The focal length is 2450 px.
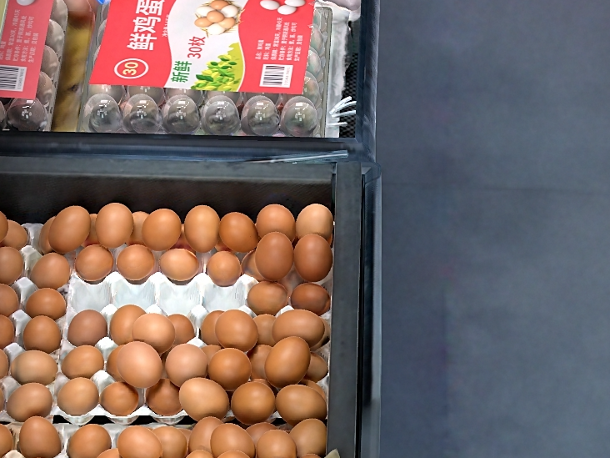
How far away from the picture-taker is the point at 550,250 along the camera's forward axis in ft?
12.682

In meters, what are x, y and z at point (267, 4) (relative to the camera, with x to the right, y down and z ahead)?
(-0.045, -0.266, 2.906)

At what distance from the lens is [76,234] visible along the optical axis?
2.687 meters

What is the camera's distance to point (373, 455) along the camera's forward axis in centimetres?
241.7

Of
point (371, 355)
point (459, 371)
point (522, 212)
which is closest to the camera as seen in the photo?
point (371, 355)

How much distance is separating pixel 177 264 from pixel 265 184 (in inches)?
5.20

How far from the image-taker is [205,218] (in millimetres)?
2689

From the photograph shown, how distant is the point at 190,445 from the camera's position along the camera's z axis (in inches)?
97.13

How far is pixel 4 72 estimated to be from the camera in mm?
2789

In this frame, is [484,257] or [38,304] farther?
[484,257]

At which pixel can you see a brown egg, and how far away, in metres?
(308, 254), 2.639 metres

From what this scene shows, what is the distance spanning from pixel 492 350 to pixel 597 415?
0.646 feet

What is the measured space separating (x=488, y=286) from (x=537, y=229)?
6.20 inches

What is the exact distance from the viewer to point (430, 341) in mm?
3716

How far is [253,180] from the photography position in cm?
270.0

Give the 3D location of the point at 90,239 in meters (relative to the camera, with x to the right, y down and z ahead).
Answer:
(-0.239, 0.011, 2.722)

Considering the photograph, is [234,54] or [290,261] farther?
[234,54]

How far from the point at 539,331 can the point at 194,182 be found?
115.3cm
